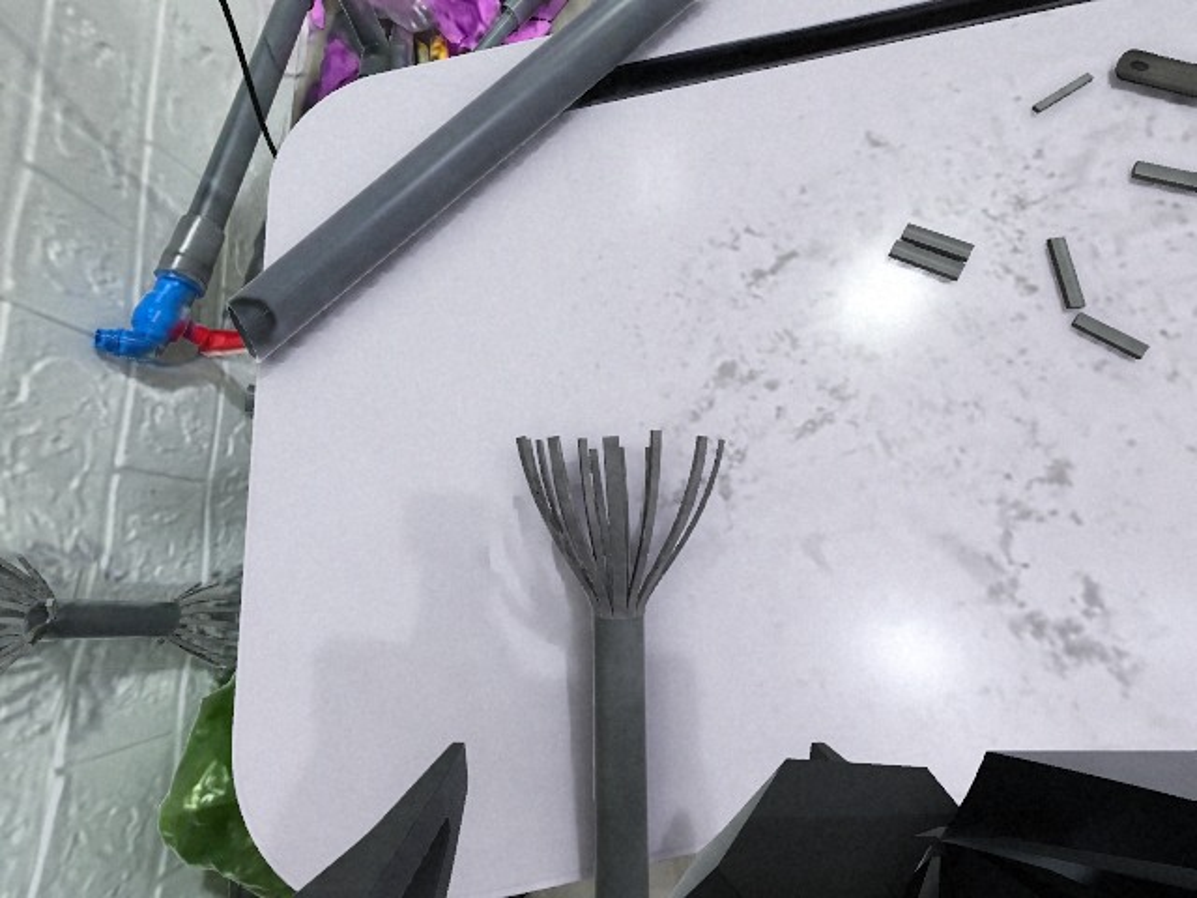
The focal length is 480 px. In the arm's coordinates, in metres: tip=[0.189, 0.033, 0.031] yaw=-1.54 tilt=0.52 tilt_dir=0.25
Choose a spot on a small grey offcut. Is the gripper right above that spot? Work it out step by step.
Small grey offcut: pixel (1108, 337)
Where the gripper would land: (643, 713)
Offset right in the picture ~ 0.181 m
Offset up in the picture ~ 0.133 m
Picture right, in the arm's axes = (cos(yaw), sin(yaw)) = (cos(-1.54), sin(-1.54)) = (0.031, -1.000)
Picture up, in the arm's axes = (-sin(yaw), cos(yaw)) = (1.000, 0.031)
Move = offset right * picture right + offset up * picture up = 0.181 * (0.031, -1.000) + 0.133 * (1.000, 0.031) = (0.139, -0.177) m
New position = tip + move = (0.189, 0.033) + (0.139, -0.177) = (0.328, -0.144) m
Distance to move = sqrt(0.139**2 + (-0.177)**2) = 0.225 m
Lined up (within 0.02 m)? 0.225 >= 0.02, so no
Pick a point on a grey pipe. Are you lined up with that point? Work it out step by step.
Grey pipe: pixel (616, 603)
Where the gripper would land: (643, 713)
Offset right in the picture ~ -0.008 m
Offset up in the picture ~ 0.035 m
Picture right, in the arm's axes = (cos(yaw), sin(yaw)) = (cos(-1.54), sin(-1.54)) = (0.031, -1.000)
Picture up, in the arm's axes = (-sin(yaw), cos(yaw)) = (1.000, 0.031)
Move = offset right * picture right + offset up * picture up = -0.008 * (0.031, -1.000) + 0.035 * (1.000, 0.031) = (0.035, 0.009) m
New position = tip + move = (0.189, 0.033) + (0.035, 0.009) = (0.224, 0.042) m
Distance to move = sqrt(0.035**2 + 0.009**2) = 0.036 m
Lined up (within 0.02 m)? 0.036 >= 0.02, so no
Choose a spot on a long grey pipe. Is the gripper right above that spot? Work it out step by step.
Long grey pipe: pixel (399, 212)
Where the gripper would land: (643, 713)
Offset right in the picture ~ -0.108 m
Offset up in the picture ~ 0.205 m
Picture right, in the arm's axes = (cos(yaw), sin(yaw)) = (cos(-1.54), sin(-1.54)) = (0.031, -1.000)
Picture up, in the arm's axes = (-sin(yaw), cos(yaw)) = (1.000, 0.031)
Move = offset right * picture right + offset up * picture up = -0.108 * (0.031, -1.000) + 0.205 * (1.000, 0.031) = (0.202, 0.114) m
New position = tip + move = (0.189, 0.033) + (0.202, 0.114) = (0.391, 0.147) m
Distance to move = sqrt(0.202**2 + 0.114**2) = 0.232 m
Lined up (within 0.02 m)? 0.232 >= 0.02, so no
